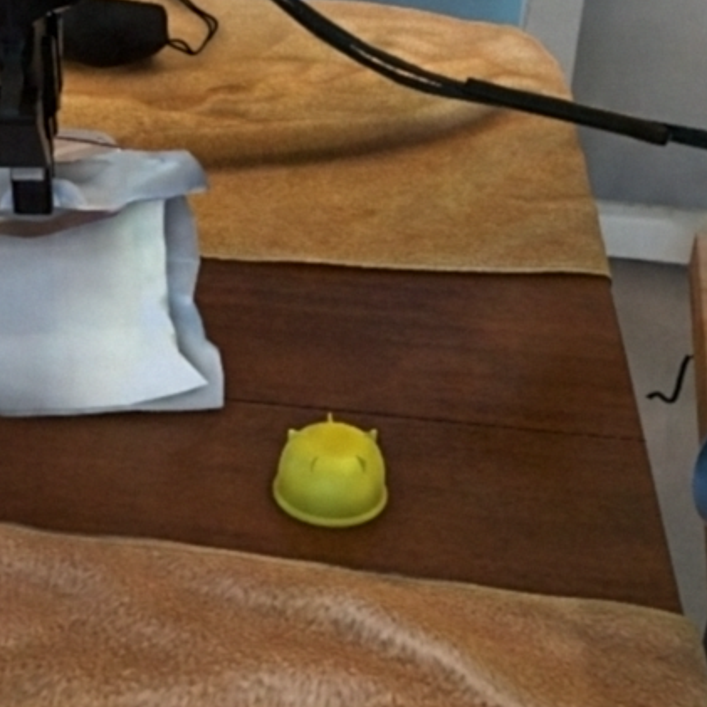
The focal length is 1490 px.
(1) Camera distance of the black bag seen at x=101, y=36 (inches)? Say it as you would aloud.
Solution: fifty inches
(2) How far would I have to move to get from pixel x=650, y=628 to the black bag seen at x=101, y=36 in a straight line (inches)? Say it as you would aloud.
Solution: thirty-one inches
(3) Is pixel x=538, y=529 nearer the camera than pixel x=622, y=308, or is it the reverse?
Solution: pixel x=538, y=529
(4) Quick one: depth of pixel x=74, y=392 (inches)? Say it as you would aloud.
Solution: thirty-three inches
(5) Depth to pixel x=650, y=628, please. [inches] Say it as you would aloud.
Solution: twenty-eight inches
